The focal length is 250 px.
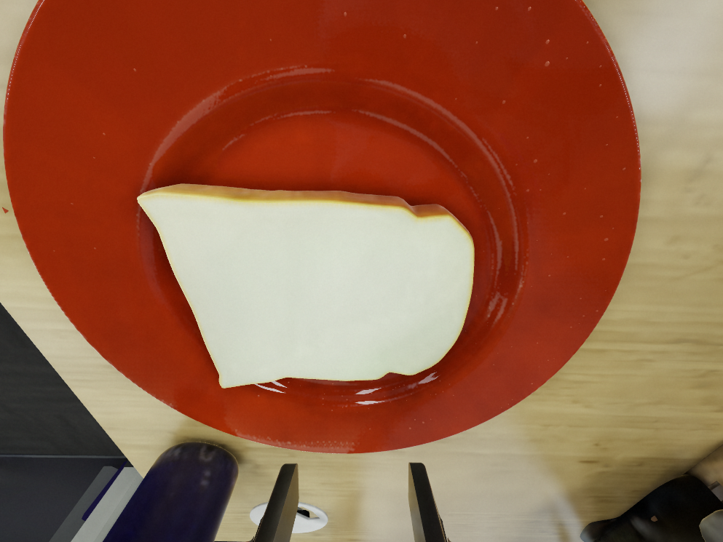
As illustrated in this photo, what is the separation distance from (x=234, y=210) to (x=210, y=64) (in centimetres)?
4.6

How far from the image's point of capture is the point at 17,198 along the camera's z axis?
0.304 feet

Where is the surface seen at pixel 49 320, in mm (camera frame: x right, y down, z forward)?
(-191, 30, 153)

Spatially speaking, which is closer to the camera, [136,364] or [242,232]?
[242,232]

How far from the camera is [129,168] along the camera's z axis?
95 mm

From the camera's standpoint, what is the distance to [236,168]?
10.6 centimetres

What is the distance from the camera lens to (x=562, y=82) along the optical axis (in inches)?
2.98

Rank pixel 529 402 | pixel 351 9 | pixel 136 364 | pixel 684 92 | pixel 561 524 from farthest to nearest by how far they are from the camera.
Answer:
pixel 561 524 → pixel 529 402 → pixel 136 364 → pixel 684 92 → pixel 351 9

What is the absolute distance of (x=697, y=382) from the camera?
0.571 feet

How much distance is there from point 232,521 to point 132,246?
0.379m

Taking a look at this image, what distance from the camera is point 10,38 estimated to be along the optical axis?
90mm

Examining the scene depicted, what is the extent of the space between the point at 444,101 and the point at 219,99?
78 mm

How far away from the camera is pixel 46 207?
0.316ft

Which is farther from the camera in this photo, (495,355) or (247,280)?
(495,355)

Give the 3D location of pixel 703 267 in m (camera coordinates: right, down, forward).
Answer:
(0.184, -0.002, 0.130)

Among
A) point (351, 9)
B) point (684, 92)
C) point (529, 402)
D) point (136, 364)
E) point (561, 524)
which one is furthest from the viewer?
point (561, 524)

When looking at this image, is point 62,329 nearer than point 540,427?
Yes

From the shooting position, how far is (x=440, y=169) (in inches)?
4.12

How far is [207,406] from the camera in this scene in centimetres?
15.8

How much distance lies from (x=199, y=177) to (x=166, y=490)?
0.739ft

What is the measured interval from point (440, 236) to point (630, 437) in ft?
0.912

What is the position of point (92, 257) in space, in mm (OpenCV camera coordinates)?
(-119, -6, 110)

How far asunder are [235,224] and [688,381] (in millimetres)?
310
